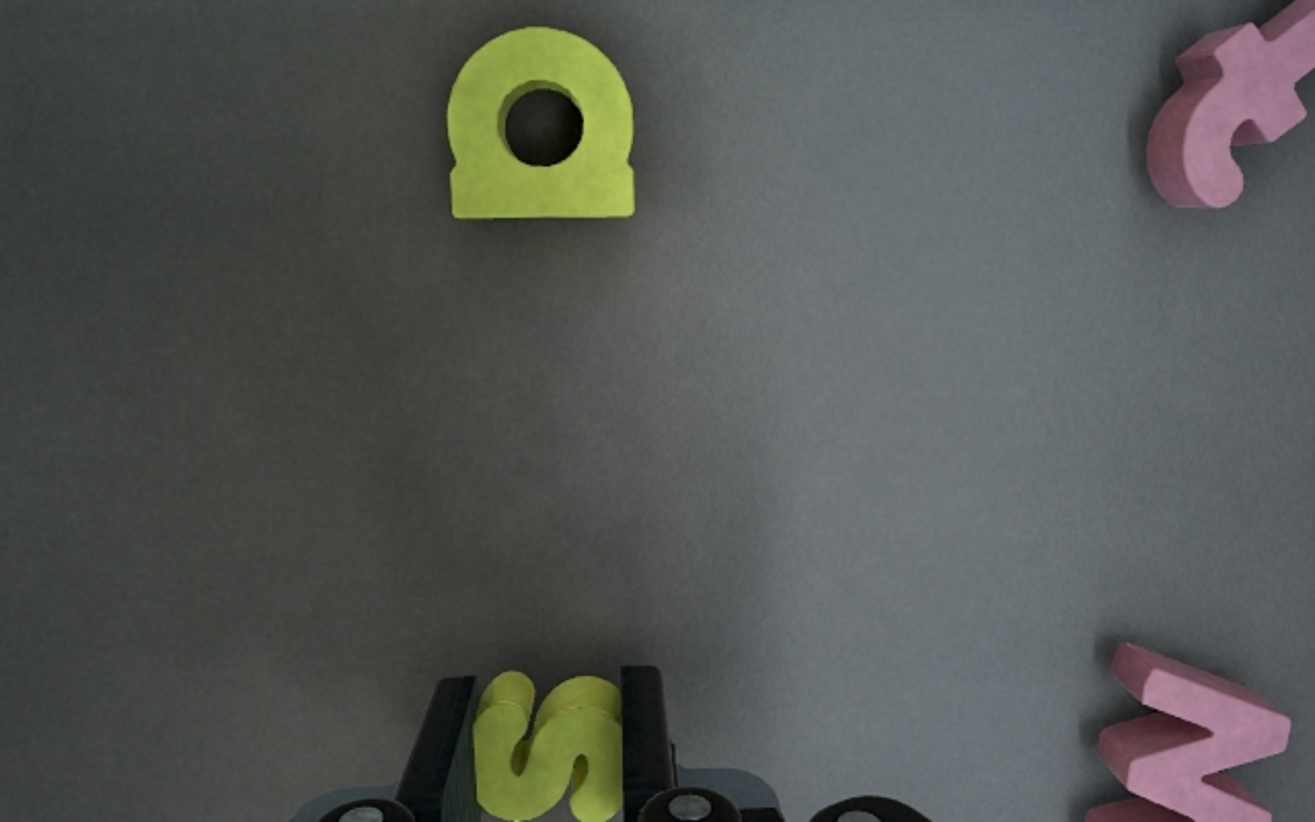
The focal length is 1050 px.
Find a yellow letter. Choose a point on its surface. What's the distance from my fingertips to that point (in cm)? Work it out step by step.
Where the fingertips would meet: pixel (552, 730), depth ≈ 16.5 cm
Yellow letter: pixel (549, 54), depth ≈ 14.2 cm
Forward = object depth - fingertip depth = 14.2 - 16.5 = -2.3 cm
Right of the fingertips ≈ 0.2 cm
Down from the fingertips ≈ -9.8 cm
Total distance = √(forward² + right² + down²) = √((-2.3)² + 0.2² + (-9.8)²) = 10.1 cm
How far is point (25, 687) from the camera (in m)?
0.169
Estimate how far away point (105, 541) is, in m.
0.164
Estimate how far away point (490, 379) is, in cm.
16.2
